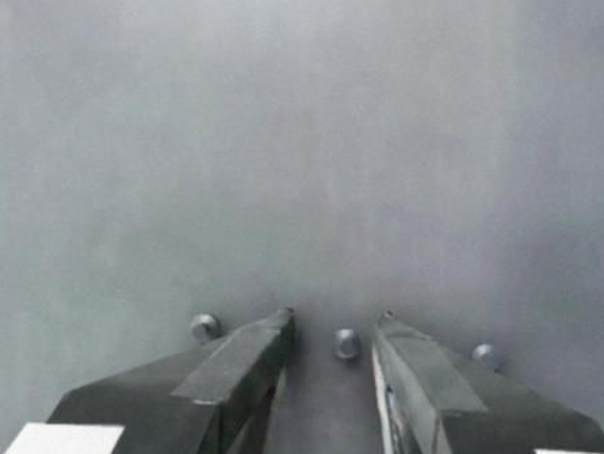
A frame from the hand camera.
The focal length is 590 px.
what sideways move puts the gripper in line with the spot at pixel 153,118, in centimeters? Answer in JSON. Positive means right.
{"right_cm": -5.2}
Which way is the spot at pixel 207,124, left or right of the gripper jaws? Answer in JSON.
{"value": "left"}
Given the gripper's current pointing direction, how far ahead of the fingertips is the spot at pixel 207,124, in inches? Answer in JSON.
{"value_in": 1.1}
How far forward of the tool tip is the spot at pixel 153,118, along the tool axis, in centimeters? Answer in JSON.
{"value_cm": 2.8}
